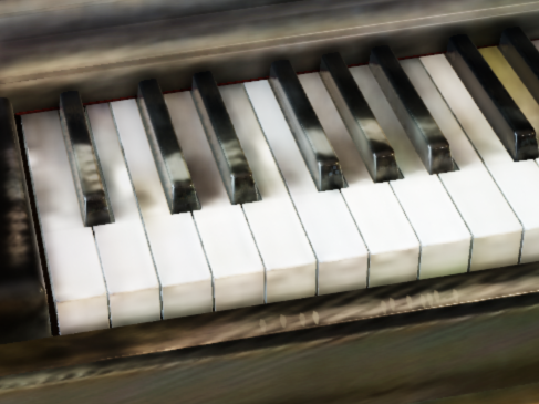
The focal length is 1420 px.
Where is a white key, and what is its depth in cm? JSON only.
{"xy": [73, 300], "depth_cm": 61.9}
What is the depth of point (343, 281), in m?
0.636
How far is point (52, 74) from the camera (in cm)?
72.3
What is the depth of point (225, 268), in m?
0.626
